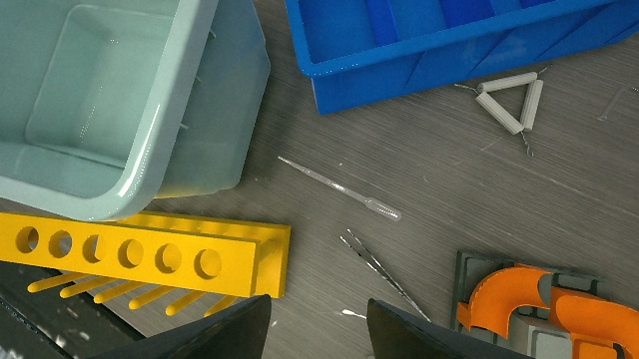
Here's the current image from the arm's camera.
the long clear plastic pipette near (387, 212) distance from viewpoint:
0.215 metres
closer: the spot at pixel (56, 291) or the white clay triangle near (530, 103):
the white clay triangle near (530, 103)
the spot at pixel (384, 270) camera range:
0.212 metres
the spot at pixel (540, 100) distance to camera:
0.223 metres
the yellow test tube rack near (177, 263) camera distance:
0.231 metres
the spot at pixel (37, 347) camera depth:
0.247 metres
the spot at pixel (2, 305) vs the spot at pixel (510, 199) closest:
the spot at pixel (510, 199)
depth reading for the spot at pixel (494, 145):
0.223 metres
